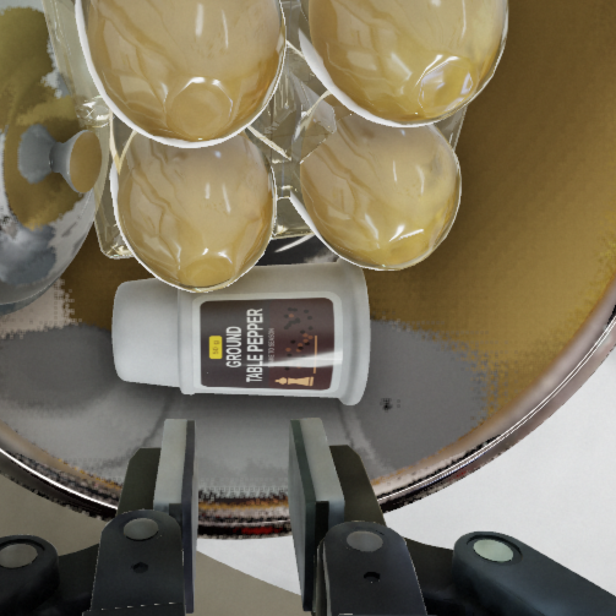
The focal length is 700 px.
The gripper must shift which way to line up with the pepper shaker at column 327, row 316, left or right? right
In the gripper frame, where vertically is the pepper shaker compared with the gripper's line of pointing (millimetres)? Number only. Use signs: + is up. +18
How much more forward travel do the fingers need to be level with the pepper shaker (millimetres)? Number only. 43
